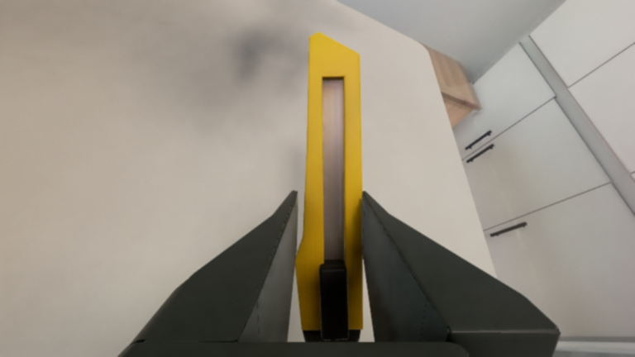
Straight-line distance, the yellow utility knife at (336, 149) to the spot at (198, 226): 14.1 cm.
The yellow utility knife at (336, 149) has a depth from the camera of 11.7 cm.
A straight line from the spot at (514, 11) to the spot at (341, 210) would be 148.0 cm long.
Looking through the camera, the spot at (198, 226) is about 19.8 cm away.
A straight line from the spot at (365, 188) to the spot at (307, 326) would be 18.5 cm long.
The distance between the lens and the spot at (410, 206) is 29.5 cm.
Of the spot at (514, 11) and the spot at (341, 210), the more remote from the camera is the spot at (514, 11).
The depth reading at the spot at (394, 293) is 7.1 cm.
